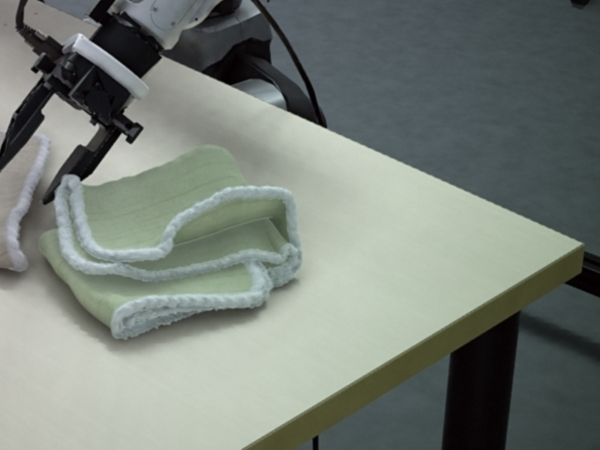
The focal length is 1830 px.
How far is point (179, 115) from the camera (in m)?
1.524
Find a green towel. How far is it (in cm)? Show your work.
Location: (122, 247)
Edge pixels: (52, 266), (297, 213)
Apparent span = sqrt((297 - 52)^2 + (266 - 213)^2) = 251 px
Physical span: about 17.7 cm
Depth = focal length * physical span / apparent span = 1830 * 17.7 / 251 = 129.0 cm
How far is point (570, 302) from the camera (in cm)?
273.4
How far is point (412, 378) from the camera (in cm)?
255.6
